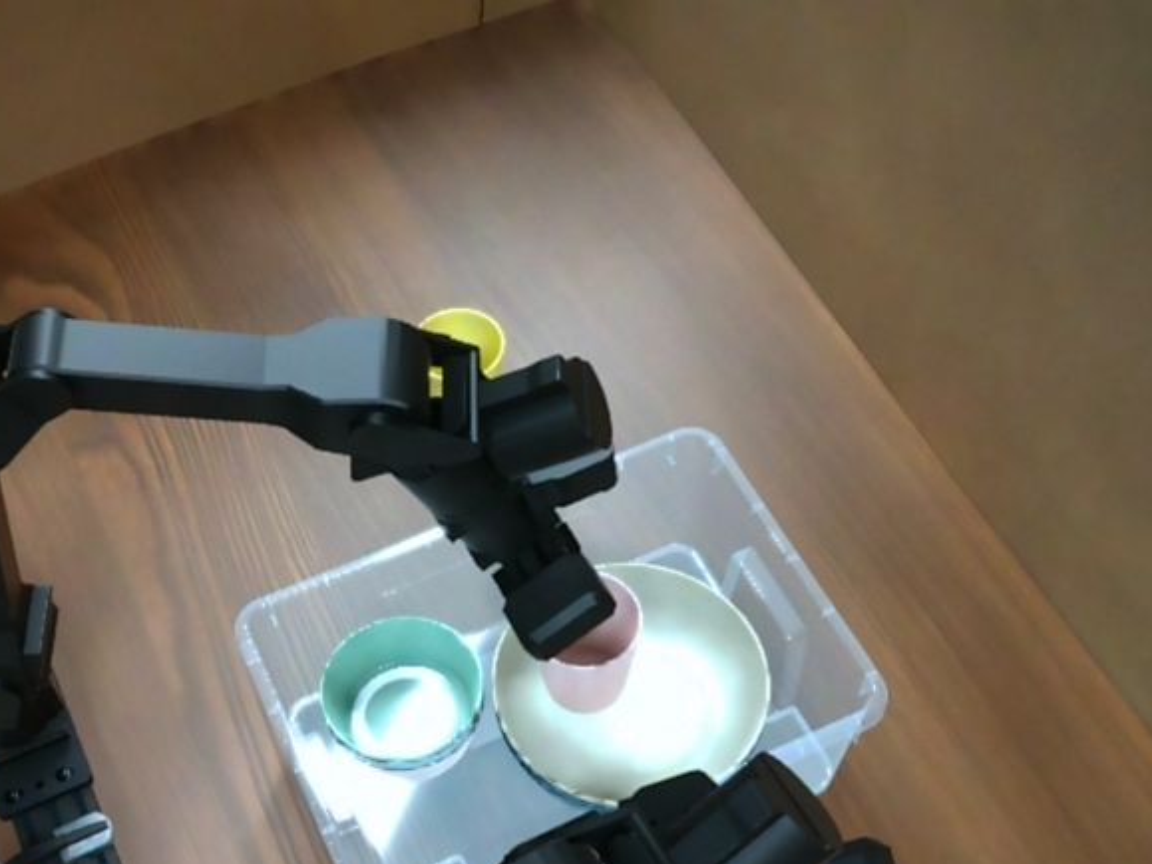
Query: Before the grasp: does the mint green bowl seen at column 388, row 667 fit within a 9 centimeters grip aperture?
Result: no
